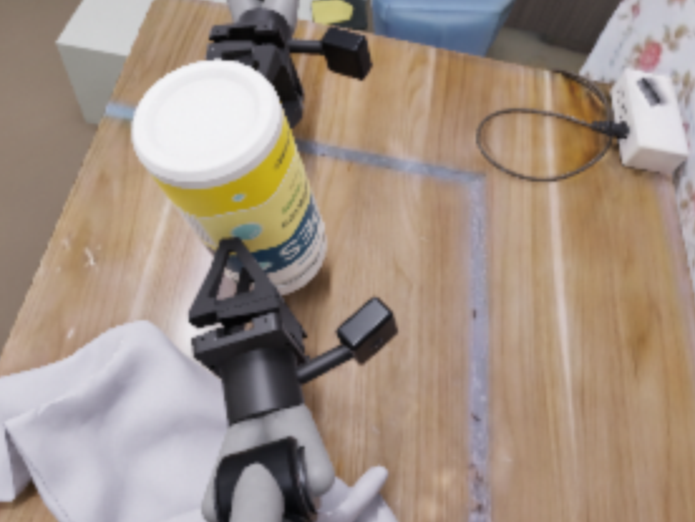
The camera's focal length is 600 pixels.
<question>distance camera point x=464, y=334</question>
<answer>about 64.3 centimeters</answer>
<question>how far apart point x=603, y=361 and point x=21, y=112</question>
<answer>about 171.3 centimeters</answer>
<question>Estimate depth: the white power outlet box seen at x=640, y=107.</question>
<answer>about 77.3 centimeters</answer>
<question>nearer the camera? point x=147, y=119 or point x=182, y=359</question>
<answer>point x=147, y=119</answer>
